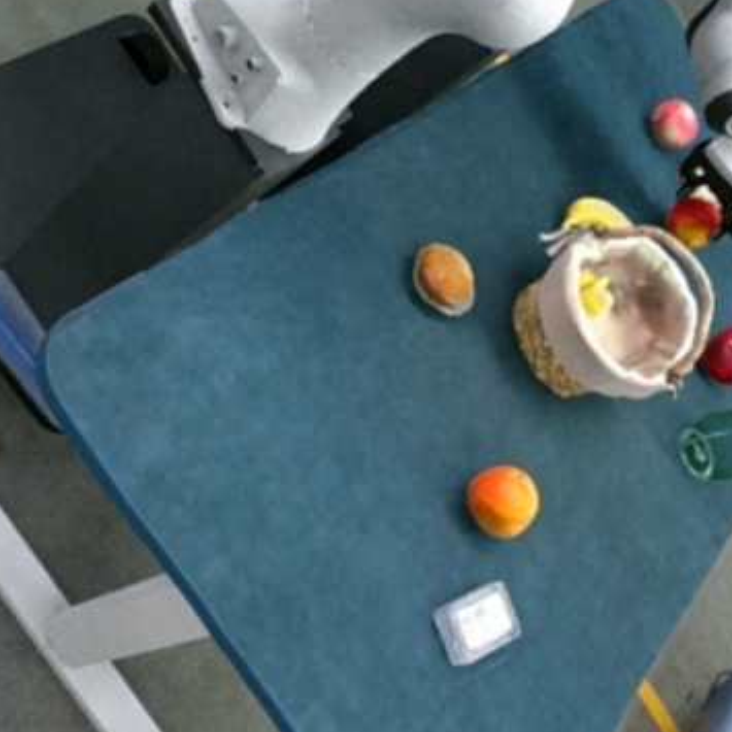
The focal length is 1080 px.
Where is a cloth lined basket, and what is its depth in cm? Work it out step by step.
Position in the image: (578, 347)
Edges: (513, 310), (712, 310)
Size in pixels = 712 - 513 = 199 px
Physical size ~ 23.7 cm
Distance = focal length * physical size / size in pixels = 1080 * 23.7 / 199 = 128.6 cm
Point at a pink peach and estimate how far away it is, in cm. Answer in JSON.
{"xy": [671, 122], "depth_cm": 165.2}
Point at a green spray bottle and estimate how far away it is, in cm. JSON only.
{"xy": [712, 452], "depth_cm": 140.6}
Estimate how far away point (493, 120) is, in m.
1.455
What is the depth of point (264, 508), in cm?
102.4
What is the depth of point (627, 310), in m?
1.404
